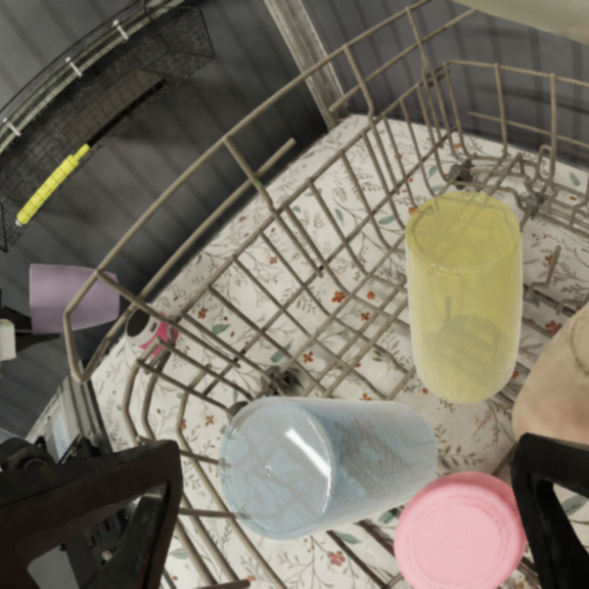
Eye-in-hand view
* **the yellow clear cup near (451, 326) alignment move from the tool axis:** 0.061 m to the right and 0.010 m up
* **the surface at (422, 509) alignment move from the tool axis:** 0.037 m to the right and 0.060 m down
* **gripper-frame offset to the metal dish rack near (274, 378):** 0.056 m to the left, 0.083 m down and 0.244 m forward
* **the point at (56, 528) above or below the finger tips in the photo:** below
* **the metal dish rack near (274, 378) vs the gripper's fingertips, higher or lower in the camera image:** higher
